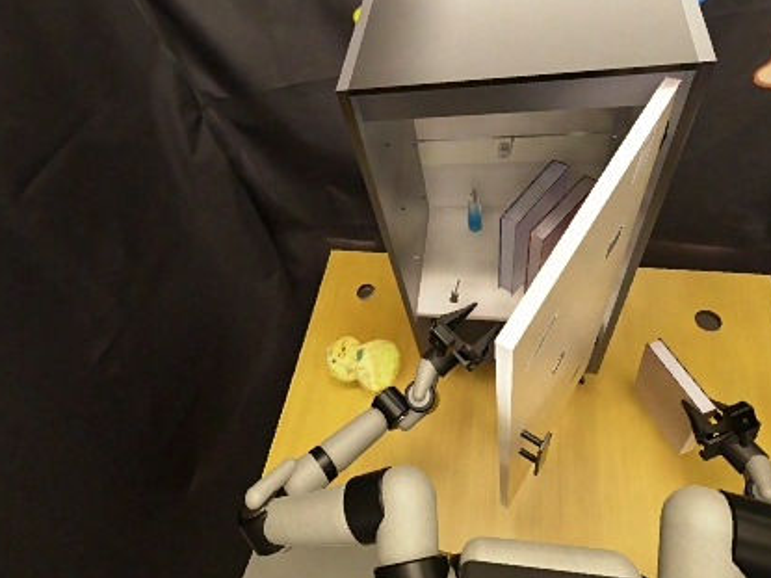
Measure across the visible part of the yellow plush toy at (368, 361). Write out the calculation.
Physical size ≈ 19.8 cm
Edge pixels: (327, 348), (397, 371)
Apparent size = √((397 − 327)² + (371 − 348)²) = 74 px
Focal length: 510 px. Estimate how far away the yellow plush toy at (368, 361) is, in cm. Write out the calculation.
Distance from the camera = focal length × physical size / apparent size = 510 × 19.8 / 74 = 136.5 cm
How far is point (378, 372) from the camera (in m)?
1.320
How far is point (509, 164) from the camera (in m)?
1.098
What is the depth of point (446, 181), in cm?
117.7
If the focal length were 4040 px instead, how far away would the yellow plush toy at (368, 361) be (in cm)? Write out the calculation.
Distance from the camera = focal length × physical size / apparent size = 4040 × 19.8 / 74 = 1081.0 cm
